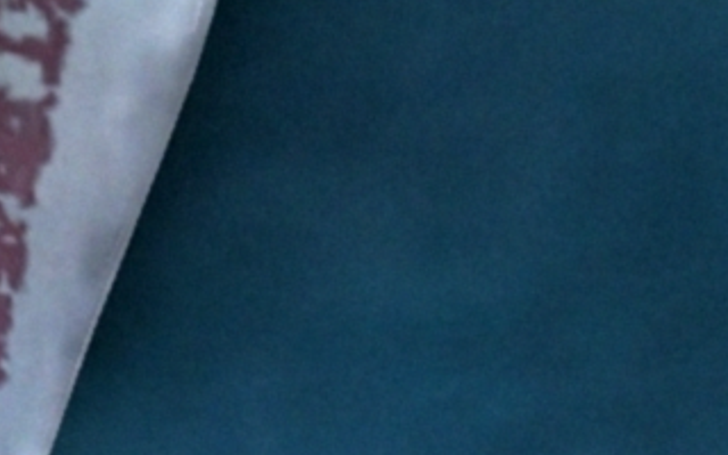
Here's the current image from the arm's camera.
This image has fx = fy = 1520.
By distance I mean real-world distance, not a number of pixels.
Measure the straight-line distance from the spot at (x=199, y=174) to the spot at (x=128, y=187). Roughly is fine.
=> About 0.03 metres.
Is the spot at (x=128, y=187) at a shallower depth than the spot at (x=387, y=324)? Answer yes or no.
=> Yes.
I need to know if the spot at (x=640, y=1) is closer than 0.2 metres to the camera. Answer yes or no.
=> Yes.
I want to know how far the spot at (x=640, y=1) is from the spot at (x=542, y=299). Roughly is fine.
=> About 0.03 metres.
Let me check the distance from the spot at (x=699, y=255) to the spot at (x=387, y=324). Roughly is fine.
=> About 0.03 metres.
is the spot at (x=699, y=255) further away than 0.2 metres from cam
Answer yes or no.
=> No.
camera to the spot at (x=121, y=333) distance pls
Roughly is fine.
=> About 0.16 metres.
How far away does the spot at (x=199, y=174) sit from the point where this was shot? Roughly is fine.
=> About 0.15 metres.
